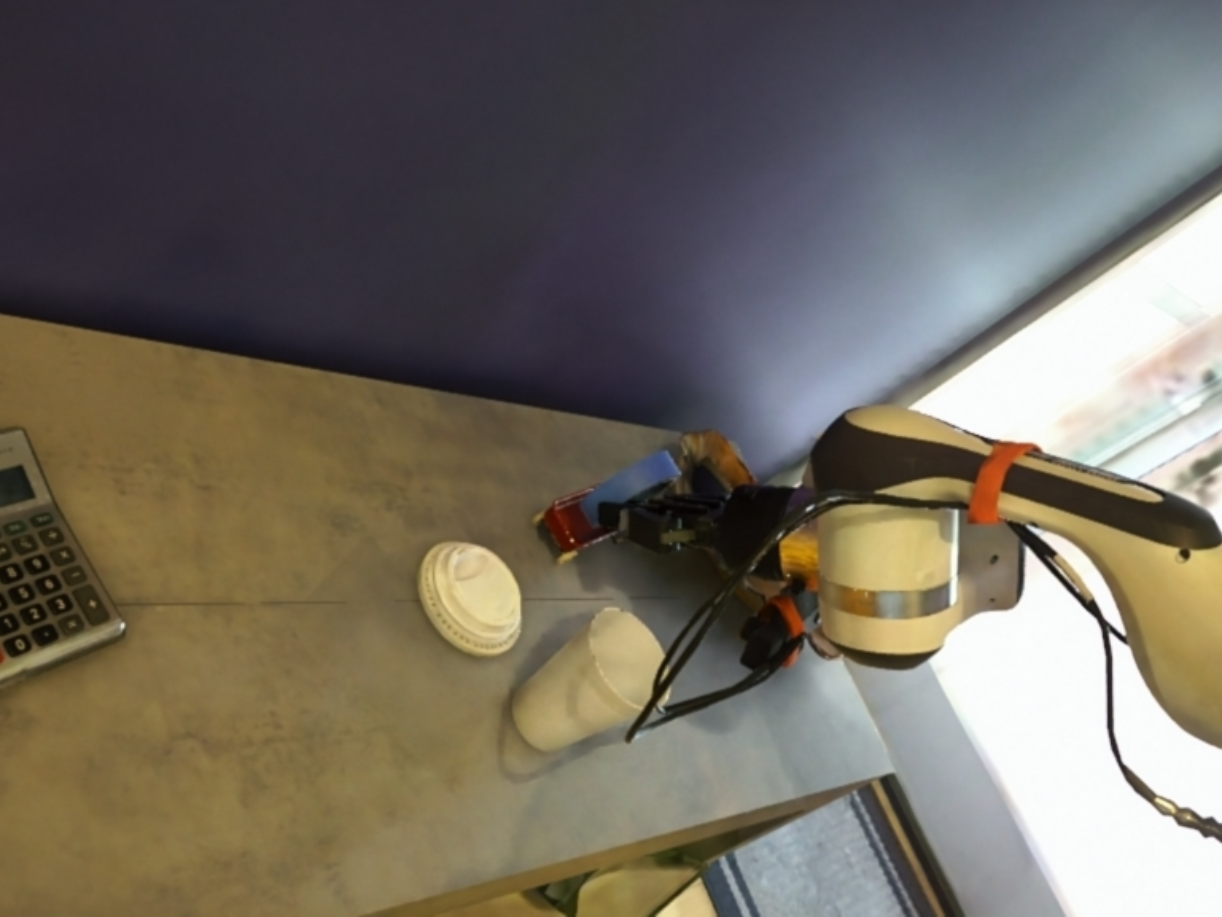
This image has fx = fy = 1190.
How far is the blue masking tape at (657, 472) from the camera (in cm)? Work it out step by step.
Physical span ~ 9.2 cm
Edge pixels: (583, 512), (674, 464)
Apparent span = sqrt((674 - 583)**2 + (512 - 464)**2) = 103 px
Depth = focal length * physical span / apparent span = 1190 * 9.2 / 103 = 106.3 cm
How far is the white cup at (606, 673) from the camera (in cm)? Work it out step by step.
Physical span ~ 12.9 cm
Edge pixels: (533, 746), (649, 632)
Apparent span = sqrt((649 - 533)**2 + (746 - 632)**2) = 163 px
Depth = focal length * physical span / apparent span = 1190 * 12.9 / 163 = 94.2 cm
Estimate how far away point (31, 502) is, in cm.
72.5
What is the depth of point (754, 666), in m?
0.93
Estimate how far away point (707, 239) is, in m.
1.13
